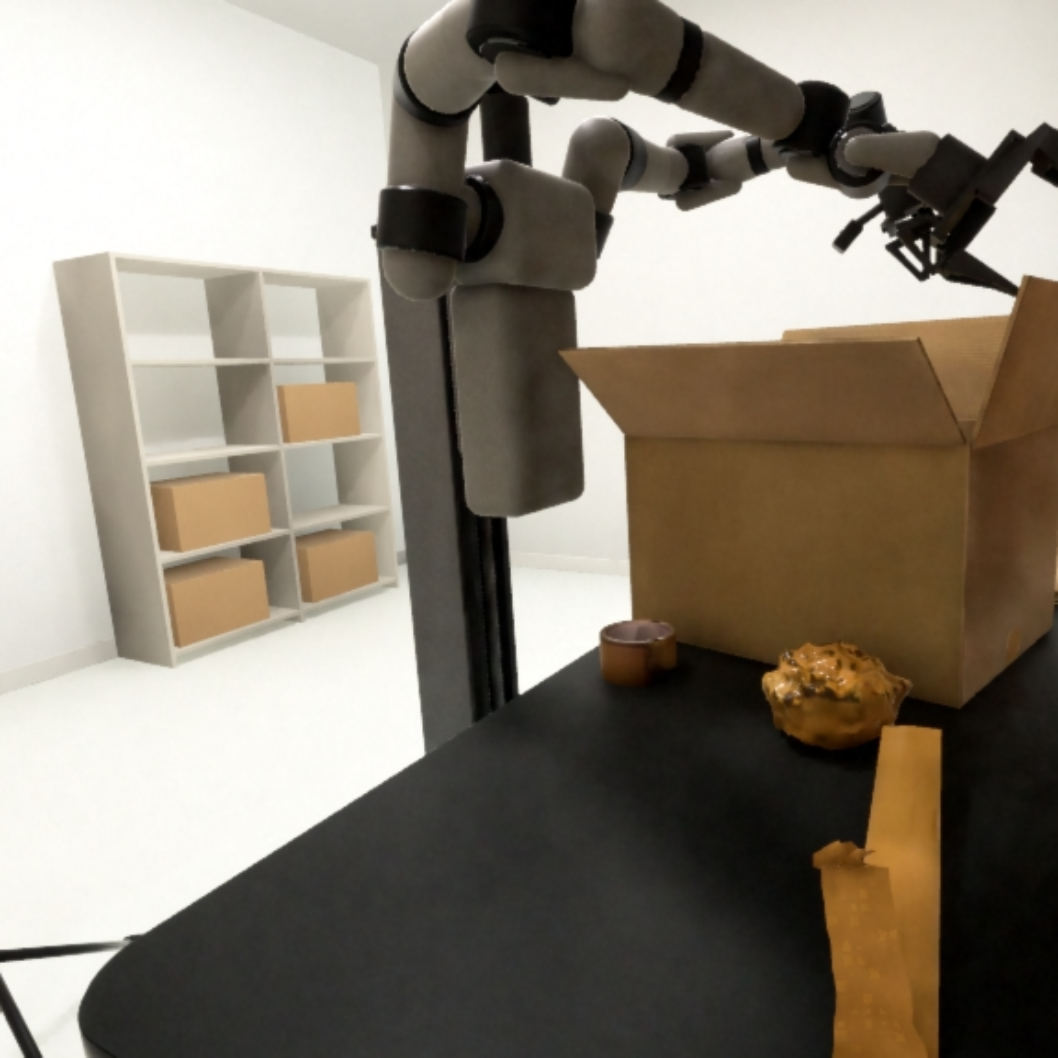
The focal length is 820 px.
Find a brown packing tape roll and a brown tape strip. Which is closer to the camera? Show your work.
Brown packing tape roll: at (621, 645), depth ≈ 85.3 cm
Brown tape strip: at (864, 935), depth ≈ 38.7 cm
Depths: 38.7 < 85.3
Closer to the camera: brown tape strip
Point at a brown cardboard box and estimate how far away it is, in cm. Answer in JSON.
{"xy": [834, 524], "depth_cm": 82.2}
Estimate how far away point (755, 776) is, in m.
0.662
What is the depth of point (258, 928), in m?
0.502
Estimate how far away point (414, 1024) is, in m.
0.422
